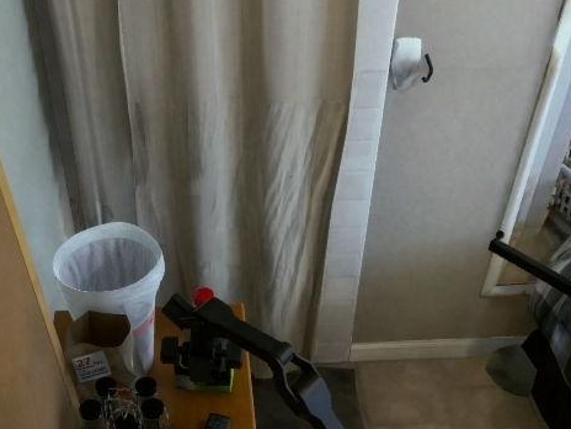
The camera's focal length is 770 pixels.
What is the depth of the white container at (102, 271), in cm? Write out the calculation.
True size ≈ 24.3 cm
Edges: (53, 266), (162, 278)
Apparent size = √((162 − 53)² + (278 − 266)²) = 110 px
Depth = focal length × true size / apparent size = 770 × 24.3 / 110 = 170.1 cm
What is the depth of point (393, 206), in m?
2.58
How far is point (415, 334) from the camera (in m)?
2.99
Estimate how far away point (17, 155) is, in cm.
184.7
